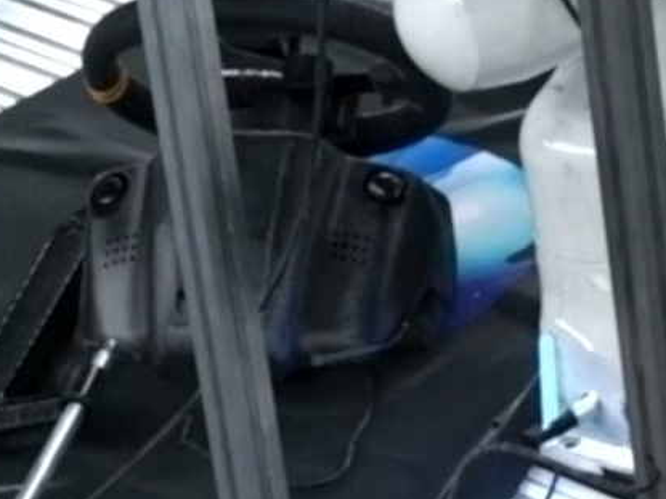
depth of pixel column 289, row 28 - 3.0m
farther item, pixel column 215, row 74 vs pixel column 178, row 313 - pixel column 178, row 313
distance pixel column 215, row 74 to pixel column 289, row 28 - 0.6m
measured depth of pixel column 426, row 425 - 3.0m
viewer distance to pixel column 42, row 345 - 3.2m
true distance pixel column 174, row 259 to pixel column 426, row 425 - 0.2m
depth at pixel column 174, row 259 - 3.1m
